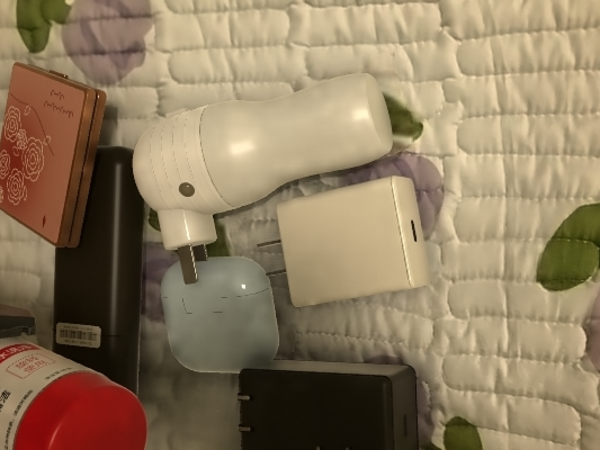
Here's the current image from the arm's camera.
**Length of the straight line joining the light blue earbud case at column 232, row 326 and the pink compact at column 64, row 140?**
approx. 10.7 centimetres

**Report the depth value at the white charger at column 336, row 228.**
approx. 33.9 centimetres

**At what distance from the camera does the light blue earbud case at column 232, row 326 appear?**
approx. 35.9 centimetres

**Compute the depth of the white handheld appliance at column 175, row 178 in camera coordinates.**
approx. 34.2 centimetres

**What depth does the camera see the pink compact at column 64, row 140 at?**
approx. 36.6 centimetres

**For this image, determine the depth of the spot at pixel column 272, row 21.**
approx. 36.1 centimetres

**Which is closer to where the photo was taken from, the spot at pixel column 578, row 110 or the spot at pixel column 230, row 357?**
the spot at pixel column 578, row 110

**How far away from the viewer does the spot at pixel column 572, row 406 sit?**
approx. 31.0 centimetres

